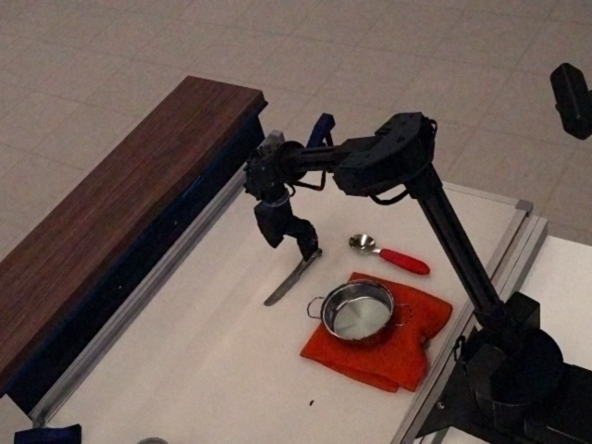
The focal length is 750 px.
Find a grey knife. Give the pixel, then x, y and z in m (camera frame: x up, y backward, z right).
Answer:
(293, 279), at (-0.086, -1.113, -0.003)

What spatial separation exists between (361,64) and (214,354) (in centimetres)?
187.4

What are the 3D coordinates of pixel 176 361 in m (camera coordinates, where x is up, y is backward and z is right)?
(-0.198, -1.062, -0.170)

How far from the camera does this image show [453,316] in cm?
100.9

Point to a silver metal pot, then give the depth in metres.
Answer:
(363, 325), 1.016 metres

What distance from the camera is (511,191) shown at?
214.0 cm

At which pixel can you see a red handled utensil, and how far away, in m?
(357,240), 1.134 m

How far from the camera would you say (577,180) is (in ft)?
6.930

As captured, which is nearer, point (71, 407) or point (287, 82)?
point (71, 407)

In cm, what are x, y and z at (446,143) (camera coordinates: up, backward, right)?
(24.3, -233.8, 46.7)

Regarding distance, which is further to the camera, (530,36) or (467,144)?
(530,36)

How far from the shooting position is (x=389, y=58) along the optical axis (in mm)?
2714

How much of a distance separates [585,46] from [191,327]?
1.946 metres

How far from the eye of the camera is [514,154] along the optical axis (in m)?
2.238

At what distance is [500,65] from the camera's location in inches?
100.18

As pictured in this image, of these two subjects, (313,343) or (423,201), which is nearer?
(423,201)

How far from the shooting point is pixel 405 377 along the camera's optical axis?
94.9 centimetres

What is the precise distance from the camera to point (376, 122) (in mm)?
2484

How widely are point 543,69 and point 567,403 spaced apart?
187.0 cm

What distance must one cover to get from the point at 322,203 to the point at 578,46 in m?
1.678
